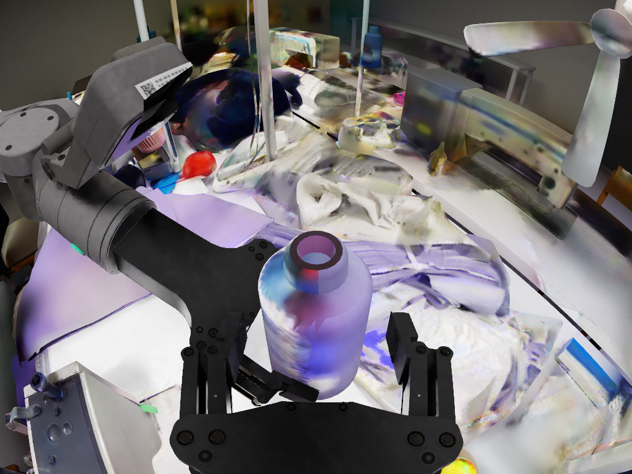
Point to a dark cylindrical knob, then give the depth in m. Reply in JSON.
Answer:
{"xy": [52, 389], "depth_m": 0.180}

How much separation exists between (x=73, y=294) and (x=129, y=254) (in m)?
0.513

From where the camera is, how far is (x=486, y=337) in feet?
1.524

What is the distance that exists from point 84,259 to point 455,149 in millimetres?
1009

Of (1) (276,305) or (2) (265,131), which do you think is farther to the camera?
(2) (265,131)

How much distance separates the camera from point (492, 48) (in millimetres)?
240

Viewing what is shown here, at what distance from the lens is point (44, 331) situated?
0.423 metres

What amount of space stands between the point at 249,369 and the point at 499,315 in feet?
1.513

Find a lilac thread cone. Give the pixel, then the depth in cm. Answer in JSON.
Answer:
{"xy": [312, 270], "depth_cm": 12.1}

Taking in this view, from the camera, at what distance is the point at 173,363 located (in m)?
0.441

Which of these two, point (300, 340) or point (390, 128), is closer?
point (300, 340)

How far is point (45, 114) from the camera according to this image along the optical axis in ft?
0.522

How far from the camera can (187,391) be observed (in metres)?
0.096

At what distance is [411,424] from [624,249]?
1.041m

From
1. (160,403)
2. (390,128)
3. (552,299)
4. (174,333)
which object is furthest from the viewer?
(390,128)

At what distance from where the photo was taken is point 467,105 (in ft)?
2.383

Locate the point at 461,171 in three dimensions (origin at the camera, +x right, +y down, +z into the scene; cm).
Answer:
(42.2, -19.1, 83.0)

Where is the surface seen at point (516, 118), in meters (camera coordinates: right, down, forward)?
(0.499, -0.295, 0.628)

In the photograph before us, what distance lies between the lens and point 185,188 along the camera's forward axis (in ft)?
2.483
